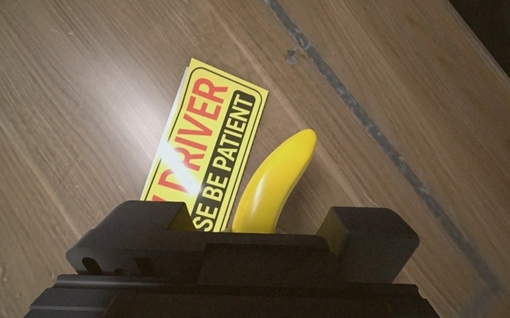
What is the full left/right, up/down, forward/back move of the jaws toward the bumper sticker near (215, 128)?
left 47 millimetres, up 63 millimetres, forward 100 millimetres
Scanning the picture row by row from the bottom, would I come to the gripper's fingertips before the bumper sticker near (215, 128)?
yes
